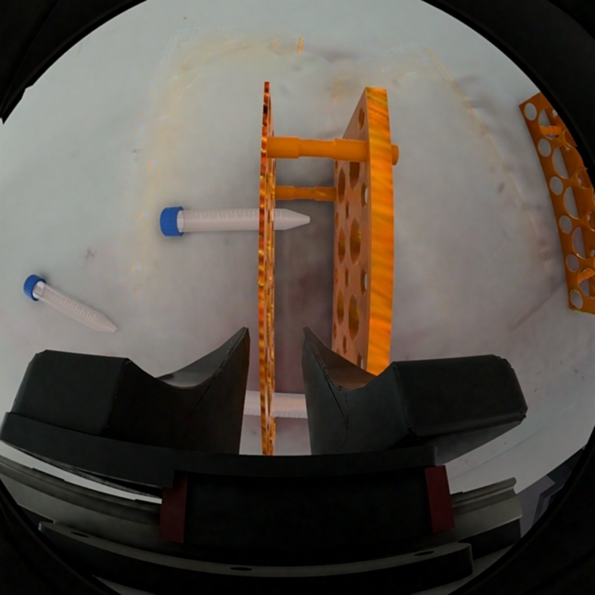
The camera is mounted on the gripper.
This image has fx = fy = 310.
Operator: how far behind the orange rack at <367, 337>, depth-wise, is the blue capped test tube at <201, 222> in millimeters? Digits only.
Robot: 71
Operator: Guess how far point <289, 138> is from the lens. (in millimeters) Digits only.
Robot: 116
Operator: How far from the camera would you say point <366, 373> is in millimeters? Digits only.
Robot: 83
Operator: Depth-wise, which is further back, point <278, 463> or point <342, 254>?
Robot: point <342, 254>
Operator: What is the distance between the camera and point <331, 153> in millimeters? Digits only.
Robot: 119
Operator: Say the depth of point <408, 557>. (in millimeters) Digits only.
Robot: 23
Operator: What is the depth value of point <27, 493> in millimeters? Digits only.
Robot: 25
